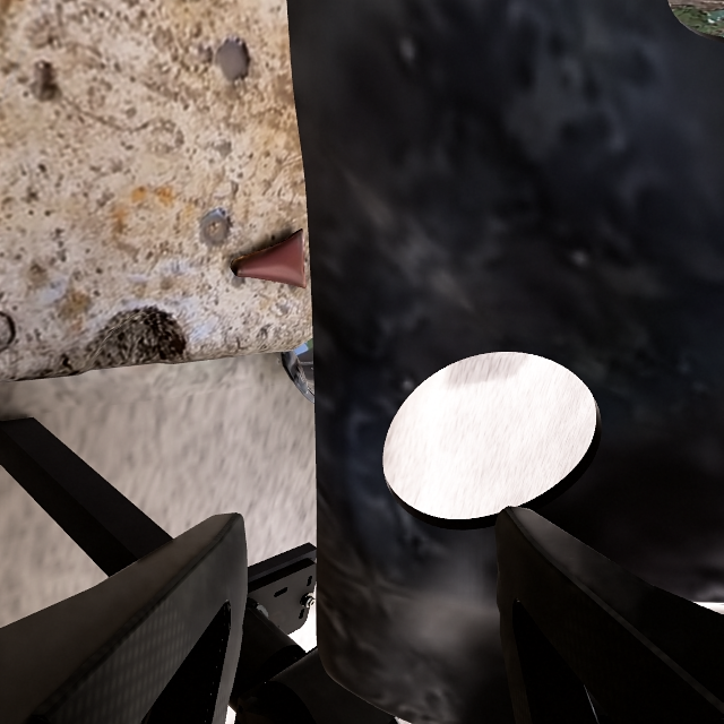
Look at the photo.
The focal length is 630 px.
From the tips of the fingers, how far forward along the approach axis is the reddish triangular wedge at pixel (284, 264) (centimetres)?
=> 33.4 cm
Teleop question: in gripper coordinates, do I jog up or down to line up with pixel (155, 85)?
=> up
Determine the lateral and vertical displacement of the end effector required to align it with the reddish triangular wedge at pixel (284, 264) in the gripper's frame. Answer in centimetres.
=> 5.3 cm to the left, 3.1 cm down
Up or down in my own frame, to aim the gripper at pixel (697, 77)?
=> up
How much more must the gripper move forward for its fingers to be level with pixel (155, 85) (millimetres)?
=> 270 mm
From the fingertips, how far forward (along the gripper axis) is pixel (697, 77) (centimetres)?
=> 2.3 cm
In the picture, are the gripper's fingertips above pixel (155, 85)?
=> no
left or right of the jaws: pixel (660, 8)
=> right
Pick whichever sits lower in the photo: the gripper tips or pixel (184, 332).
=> the gripper tips
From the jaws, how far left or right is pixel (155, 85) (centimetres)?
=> 10.8 cm to the left
